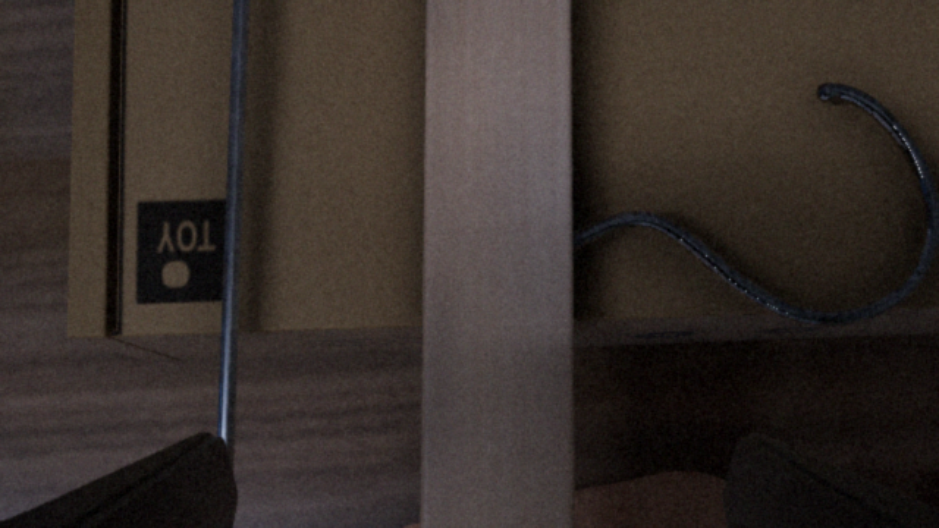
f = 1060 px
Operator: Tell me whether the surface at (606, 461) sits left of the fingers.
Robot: nope
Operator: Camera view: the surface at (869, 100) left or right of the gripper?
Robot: right
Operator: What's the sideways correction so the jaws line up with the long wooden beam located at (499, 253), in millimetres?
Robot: right: 4 millimetres
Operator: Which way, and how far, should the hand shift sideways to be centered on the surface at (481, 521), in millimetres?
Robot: right: 1 millimetre
